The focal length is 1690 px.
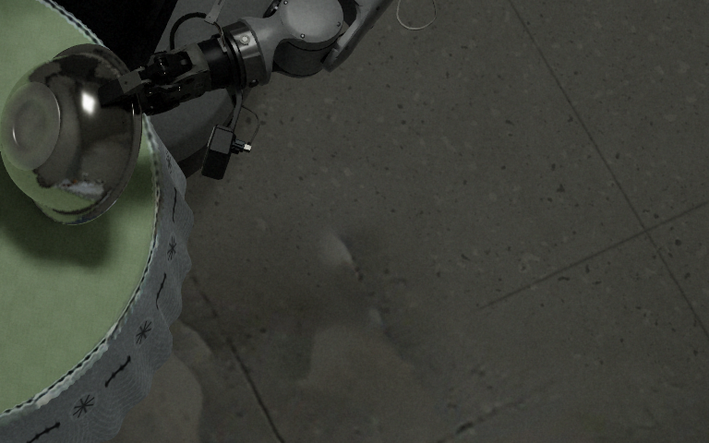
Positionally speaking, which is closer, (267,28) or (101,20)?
(267,28)

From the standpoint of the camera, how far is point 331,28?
1923mm

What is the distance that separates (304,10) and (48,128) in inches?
12.51

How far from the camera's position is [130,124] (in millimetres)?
1894

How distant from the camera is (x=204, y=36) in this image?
9.025 ft

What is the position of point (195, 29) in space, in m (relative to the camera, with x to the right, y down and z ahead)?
(-0.260, -0.314, 2.755)

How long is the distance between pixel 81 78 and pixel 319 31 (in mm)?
273

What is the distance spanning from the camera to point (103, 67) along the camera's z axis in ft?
6.28

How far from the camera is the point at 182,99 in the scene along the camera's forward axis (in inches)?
76.21

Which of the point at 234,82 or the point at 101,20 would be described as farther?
the point at 101,20

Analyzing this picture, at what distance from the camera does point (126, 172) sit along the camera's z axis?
6.231 feet

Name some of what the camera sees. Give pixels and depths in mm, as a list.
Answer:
- large steel bowl (102, 160): 1881 mm

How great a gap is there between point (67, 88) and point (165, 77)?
0.358 ft

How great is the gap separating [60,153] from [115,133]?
6.5 centimetres

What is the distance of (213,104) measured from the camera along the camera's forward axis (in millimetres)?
2765

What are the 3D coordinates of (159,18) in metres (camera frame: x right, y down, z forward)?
(-0.323, -0.335, 2.795)

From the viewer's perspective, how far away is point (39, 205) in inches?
78.32
